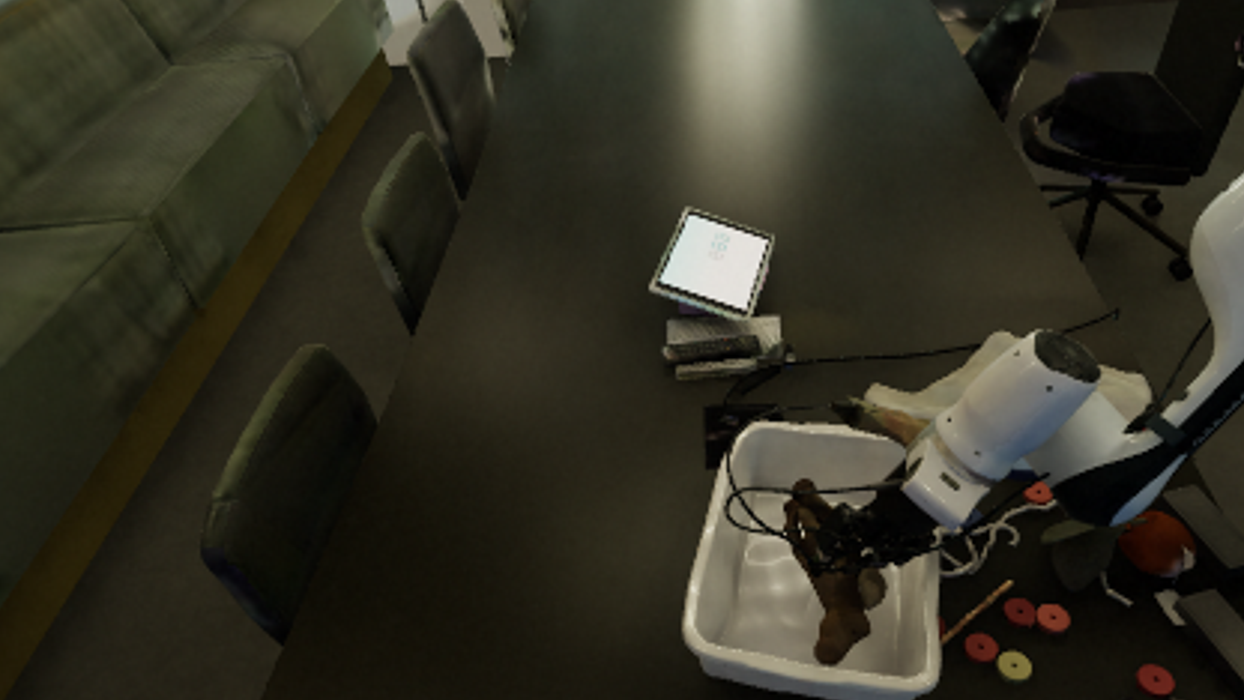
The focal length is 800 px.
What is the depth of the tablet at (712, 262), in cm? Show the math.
Real span ≈ 17.5 cm
Edge pixels: (667, 248), (761, 279)
Span in the image = √((761 − 667)² + (279 − 248)²) = 99 px
Distance from the camera = focal length × real span / span in the image = 800 × 17.5 / 99 = 141.4 cm
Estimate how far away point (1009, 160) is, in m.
1.71
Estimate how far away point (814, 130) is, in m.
1.87
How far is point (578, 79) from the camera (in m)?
2.19
